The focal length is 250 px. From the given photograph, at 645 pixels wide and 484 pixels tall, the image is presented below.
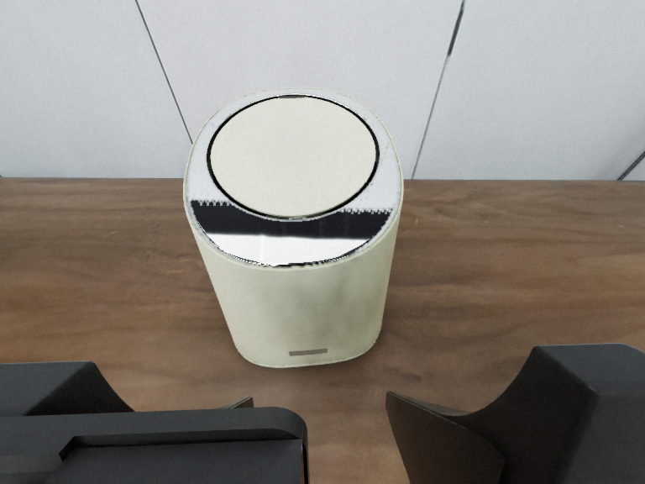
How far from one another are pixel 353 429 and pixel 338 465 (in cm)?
2.1

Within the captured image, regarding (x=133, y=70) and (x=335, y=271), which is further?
(x=133, y=70)

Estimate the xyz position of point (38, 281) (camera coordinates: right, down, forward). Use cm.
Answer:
(-28.9, 4.1, 25.2)

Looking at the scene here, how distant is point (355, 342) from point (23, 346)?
275 millimetres

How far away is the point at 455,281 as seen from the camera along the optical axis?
25.0 cm

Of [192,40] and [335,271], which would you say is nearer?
[335,271]

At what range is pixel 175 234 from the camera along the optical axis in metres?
0.30

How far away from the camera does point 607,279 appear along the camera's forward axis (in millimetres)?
252

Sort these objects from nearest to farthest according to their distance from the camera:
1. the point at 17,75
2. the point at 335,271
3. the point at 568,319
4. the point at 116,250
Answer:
the point at 335,271 < the point at 568,319 < the point at 116,250 < the point at 17,75

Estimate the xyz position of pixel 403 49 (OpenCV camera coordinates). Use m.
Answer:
(0.106, -0.251, 0.324)

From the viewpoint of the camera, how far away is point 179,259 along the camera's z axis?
27.2cm

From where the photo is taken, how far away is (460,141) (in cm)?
40.6

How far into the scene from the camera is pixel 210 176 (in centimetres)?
14.0

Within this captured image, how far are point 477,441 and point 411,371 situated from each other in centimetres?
14.1

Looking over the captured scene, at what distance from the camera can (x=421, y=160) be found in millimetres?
429

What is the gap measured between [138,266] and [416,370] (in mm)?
289

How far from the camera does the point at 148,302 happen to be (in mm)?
235
